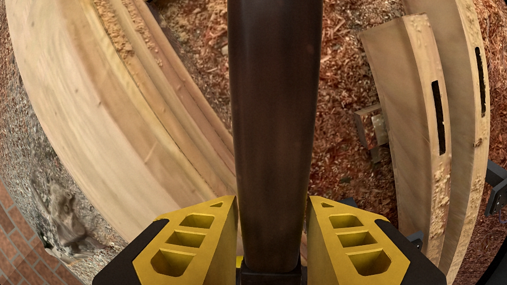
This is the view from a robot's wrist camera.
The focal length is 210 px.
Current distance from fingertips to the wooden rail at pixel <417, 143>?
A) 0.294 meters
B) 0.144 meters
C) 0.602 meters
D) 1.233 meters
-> A
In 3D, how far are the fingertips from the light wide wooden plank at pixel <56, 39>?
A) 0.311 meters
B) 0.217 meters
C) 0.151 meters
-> A
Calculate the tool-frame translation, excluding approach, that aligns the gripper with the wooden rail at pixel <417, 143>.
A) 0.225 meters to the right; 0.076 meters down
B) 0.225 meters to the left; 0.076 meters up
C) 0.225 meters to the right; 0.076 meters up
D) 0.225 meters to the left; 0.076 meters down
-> A
